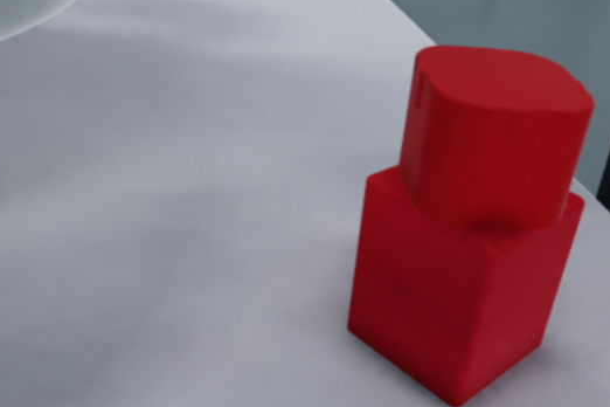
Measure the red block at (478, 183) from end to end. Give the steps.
Physical size ≈ 6.5 cm
Opposite edges: (416, 381), (520, 51)
Apparent size = sqrt((520 - 416)^2 + (381 - 51)^2) = 346 px
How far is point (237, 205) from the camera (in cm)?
19.3
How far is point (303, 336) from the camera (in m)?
0.155
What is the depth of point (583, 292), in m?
0.183
